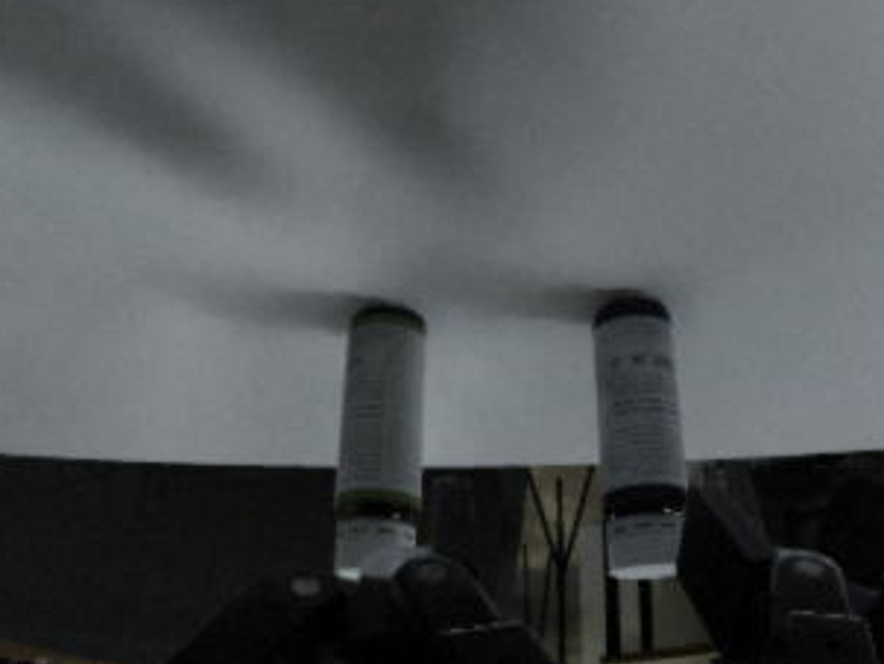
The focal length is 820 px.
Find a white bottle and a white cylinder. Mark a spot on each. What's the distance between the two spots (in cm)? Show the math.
White bottle: at (657, 478), depth: about 20.6 cm
White cylinder: at (370, 457), depth: about 21.7 cm
Gap in the image plane: about 7.5 cm
Depth gap = 21.7 - 20.6 = 1.1 cm
Total distance = sqrt(gap in the image plane^2 + depth gap^2) = sqrt(7.5^2 + 1.1^2) = 7.6 cm
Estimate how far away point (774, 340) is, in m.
0.260
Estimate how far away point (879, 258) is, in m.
0.213
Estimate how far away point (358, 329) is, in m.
0.239
